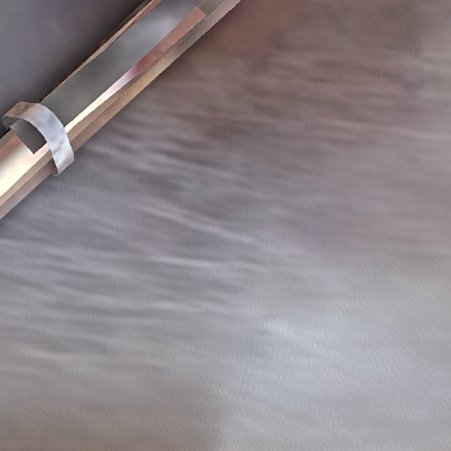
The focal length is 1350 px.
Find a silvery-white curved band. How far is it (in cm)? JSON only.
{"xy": [38, 119], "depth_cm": 71.9}
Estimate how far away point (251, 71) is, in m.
0.803
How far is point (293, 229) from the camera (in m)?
0.777
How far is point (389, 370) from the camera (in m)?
0.763
